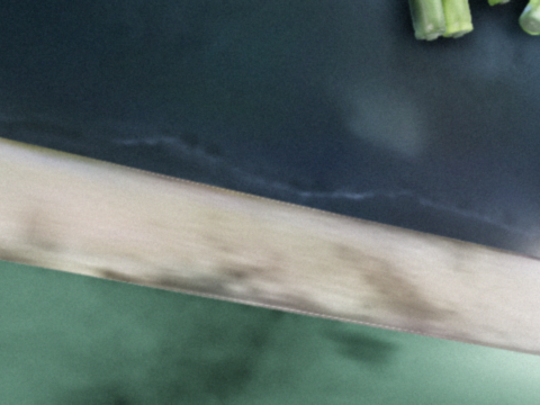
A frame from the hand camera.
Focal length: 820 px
Q: The spot at (204, 276) further away than the spot at (494, 335)?
A: nope
Q: Please tell me the depth of the spot at (387, 217) as seen from the camera.
A: 37.0 cm
Q: The spot at (215, 19) is how far from the camera?
A: 34.0 cm
Q: Answer this for the image: the spot at (162, 362) closer to the camera than the spot at (475, 41)?
A: yep
